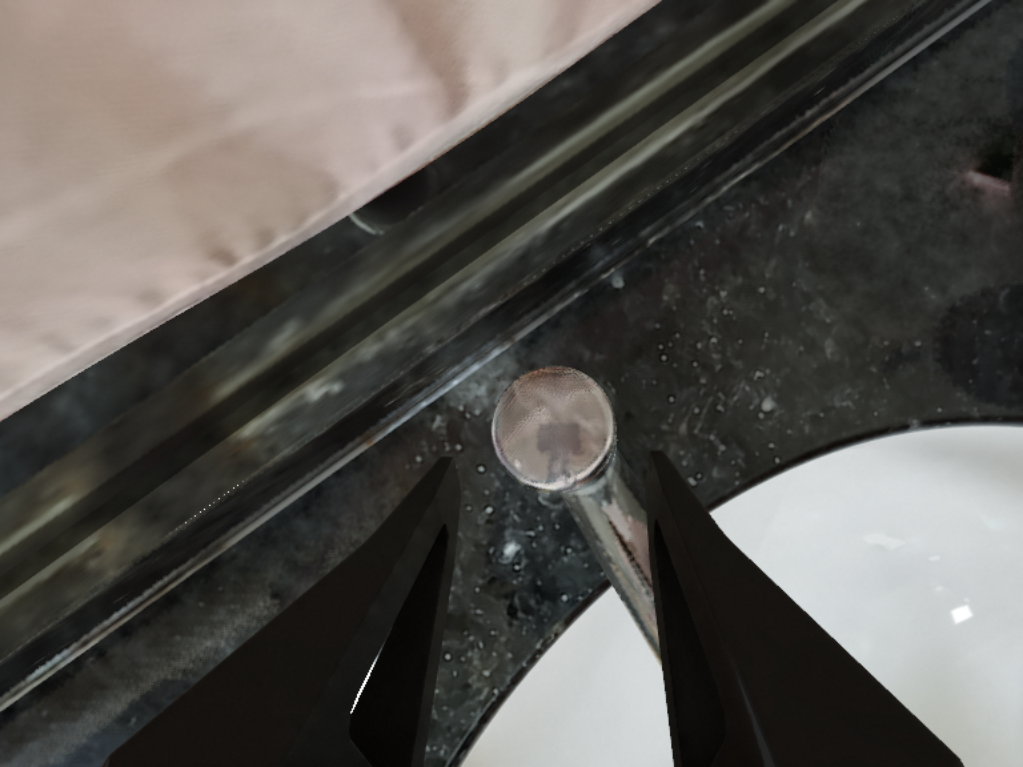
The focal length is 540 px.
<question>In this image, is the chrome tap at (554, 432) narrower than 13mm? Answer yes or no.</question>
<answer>No.</answer>
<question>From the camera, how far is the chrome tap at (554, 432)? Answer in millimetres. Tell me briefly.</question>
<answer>Looking through the camera, the chrome tap at (554, 432) is about 133mm away.</answer>
